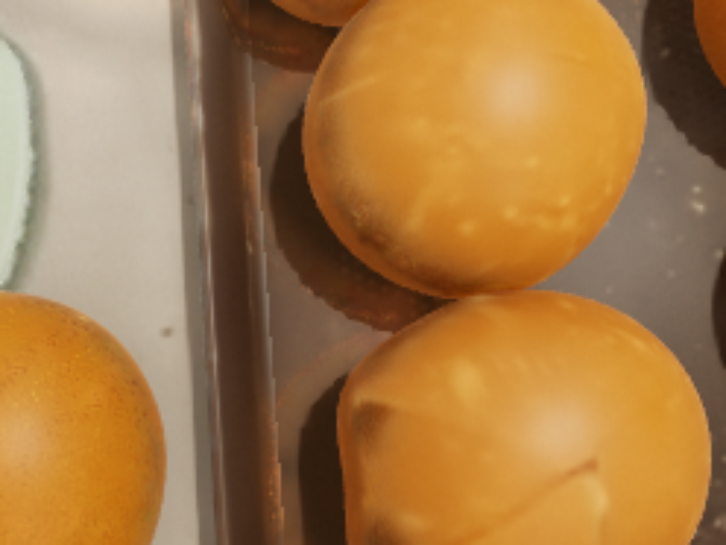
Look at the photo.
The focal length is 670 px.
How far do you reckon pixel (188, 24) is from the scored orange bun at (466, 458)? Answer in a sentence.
They're about 6.2 inches apart.

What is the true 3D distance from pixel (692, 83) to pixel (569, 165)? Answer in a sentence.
The distance is about 4.2 inches.

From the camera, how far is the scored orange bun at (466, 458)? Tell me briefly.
Looks like 6.1 inches.

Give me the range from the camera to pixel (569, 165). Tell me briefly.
Roughly 6.9 inches.

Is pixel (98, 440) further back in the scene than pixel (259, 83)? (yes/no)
No.

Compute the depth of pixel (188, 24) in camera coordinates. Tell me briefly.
8.5 inches.

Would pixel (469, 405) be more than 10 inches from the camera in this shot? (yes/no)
No.

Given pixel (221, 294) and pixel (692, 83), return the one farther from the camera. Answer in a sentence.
Pixel (692, 83) lies farther out.

